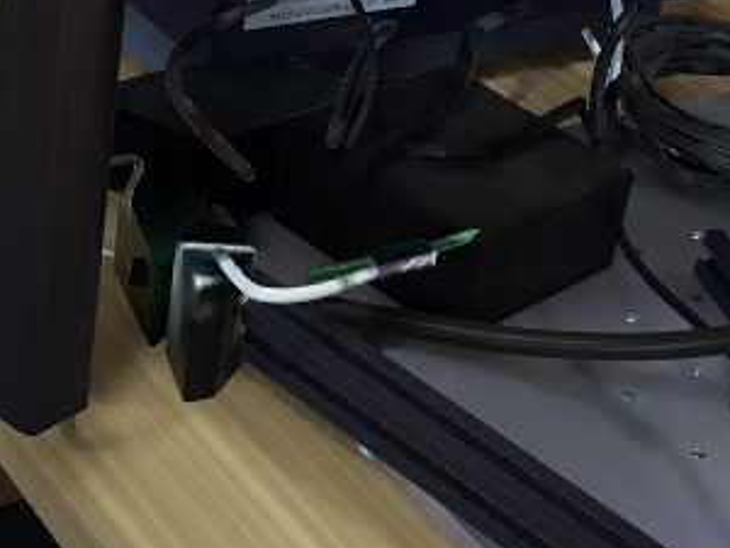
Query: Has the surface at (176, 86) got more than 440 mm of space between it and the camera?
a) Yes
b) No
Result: a) Yes
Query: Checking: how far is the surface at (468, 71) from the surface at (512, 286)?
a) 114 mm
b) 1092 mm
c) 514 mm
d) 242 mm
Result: a) 114 mm
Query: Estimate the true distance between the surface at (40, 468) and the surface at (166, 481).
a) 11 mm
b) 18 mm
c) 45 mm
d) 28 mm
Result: c) 45 mm
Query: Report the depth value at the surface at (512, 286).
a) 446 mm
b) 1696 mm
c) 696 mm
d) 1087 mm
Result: c) 696 mm
